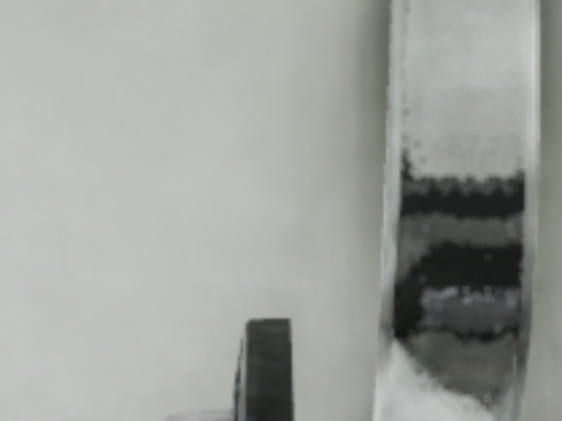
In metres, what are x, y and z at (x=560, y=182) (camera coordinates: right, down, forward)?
(0.047, -0.005, 0.178)

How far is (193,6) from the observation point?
171 mm

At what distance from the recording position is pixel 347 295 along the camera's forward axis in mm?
190

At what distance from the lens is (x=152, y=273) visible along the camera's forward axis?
7.57 inches

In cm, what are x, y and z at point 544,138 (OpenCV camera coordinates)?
(4.4, -1.2, 17.5)

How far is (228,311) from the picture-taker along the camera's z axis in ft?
0.637

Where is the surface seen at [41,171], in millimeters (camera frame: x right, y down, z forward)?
(-44, -7, 186)

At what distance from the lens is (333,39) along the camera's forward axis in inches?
6.74

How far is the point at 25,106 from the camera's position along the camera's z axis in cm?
18.1

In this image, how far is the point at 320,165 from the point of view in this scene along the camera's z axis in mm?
180

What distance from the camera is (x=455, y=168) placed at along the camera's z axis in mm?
157

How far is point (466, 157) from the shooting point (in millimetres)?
157
